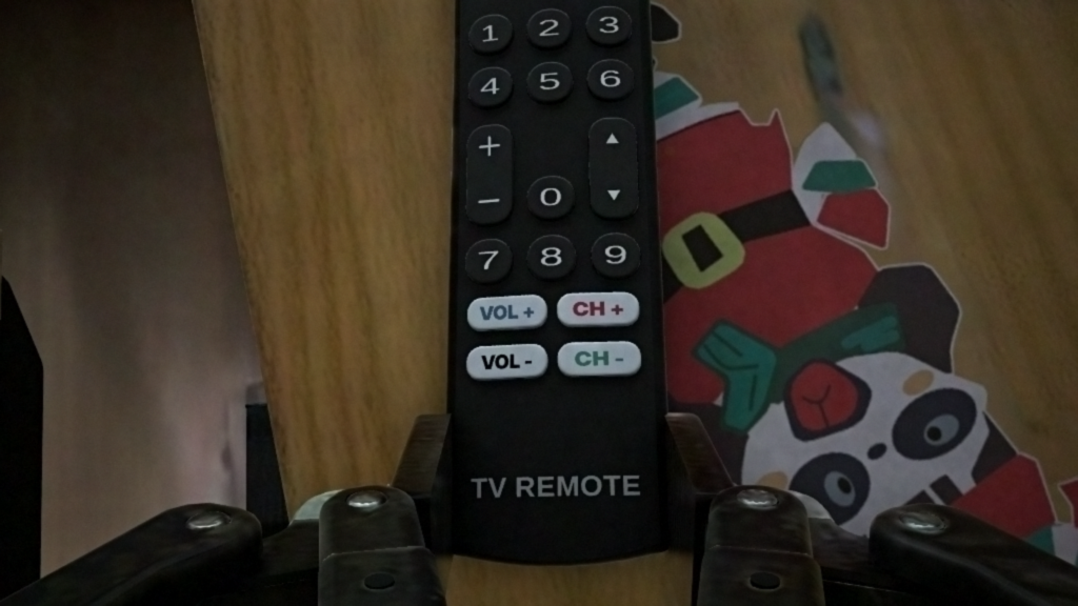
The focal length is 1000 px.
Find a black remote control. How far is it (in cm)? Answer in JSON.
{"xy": [579, 206], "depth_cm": 17.5}
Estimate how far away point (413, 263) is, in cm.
21.0
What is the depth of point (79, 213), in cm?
122.1
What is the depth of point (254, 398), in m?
1.165
